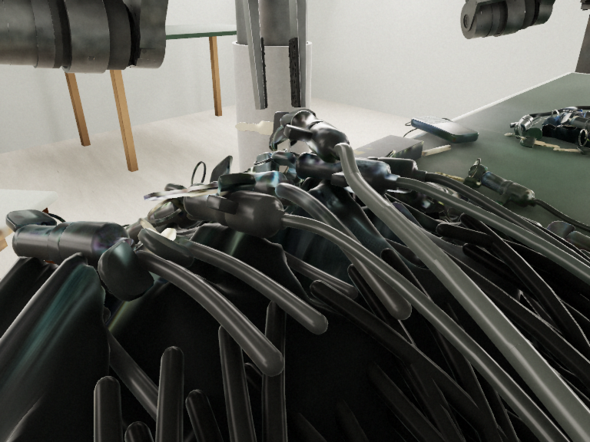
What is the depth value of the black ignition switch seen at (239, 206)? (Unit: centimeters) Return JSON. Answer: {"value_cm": 20.3}
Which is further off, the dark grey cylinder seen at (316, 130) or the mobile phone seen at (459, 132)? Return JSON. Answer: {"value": "mobile phone"}
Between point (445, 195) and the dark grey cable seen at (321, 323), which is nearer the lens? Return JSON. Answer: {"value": "dark grey cable seen at (321, 323)"}
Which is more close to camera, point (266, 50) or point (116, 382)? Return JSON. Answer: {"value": "point (116, 382)"}
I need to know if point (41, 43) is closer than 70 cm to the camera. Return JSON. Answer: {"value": true}
